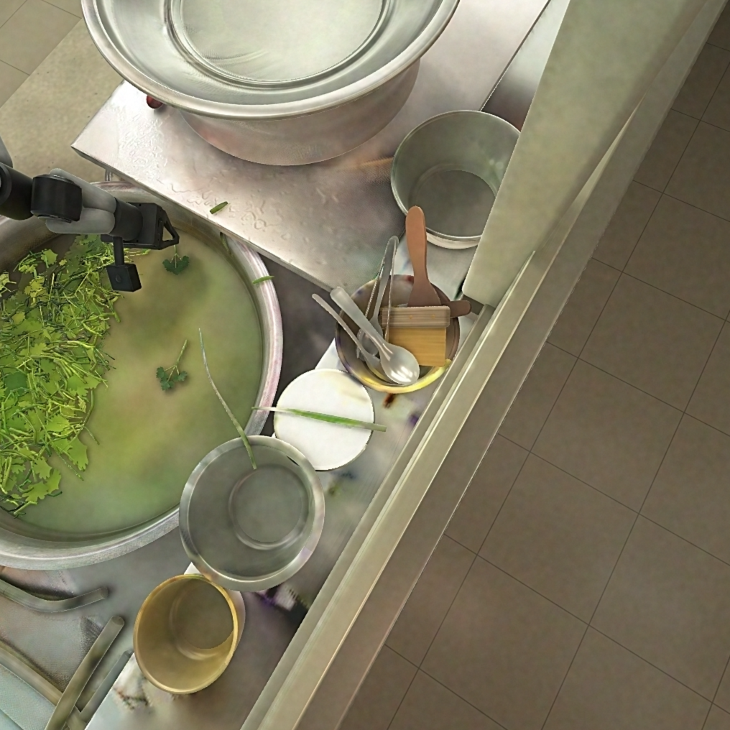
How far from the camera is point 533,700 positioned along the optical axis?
1.353 m

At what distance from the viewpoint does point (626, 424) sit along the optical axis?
5.053ft

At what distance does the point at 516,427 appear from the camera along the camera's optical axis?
5.122 ft

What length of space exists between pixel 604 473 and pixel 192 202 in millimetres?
1513

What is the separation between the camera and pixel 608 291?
5.462ft

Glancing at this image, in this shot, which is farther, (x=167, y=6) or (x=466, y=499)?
(x=466, y=499)

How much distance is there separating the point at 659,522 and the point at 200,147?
1.719m

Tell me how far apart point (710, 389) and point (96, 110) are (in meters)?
2.854

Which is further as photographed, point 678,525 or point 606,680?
point 678,525

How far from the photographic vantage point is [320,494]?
0.536 meters

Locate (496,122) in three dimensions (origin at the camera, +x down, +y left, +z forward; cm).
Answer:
(-36.0, -19.5, 64.3)

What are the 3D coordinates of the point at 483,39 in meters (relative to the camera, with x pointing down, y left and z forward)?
(-0.586, -0.215, 0.781)

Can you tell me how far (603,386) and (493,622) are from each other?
0.903 meters

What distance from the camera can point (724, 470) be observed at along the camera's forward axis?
1.483 meters

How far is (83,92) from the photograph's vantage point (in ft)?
6.770

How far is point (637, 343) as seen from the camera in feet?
5.279

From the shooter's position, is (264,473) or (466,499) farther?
(466,499)
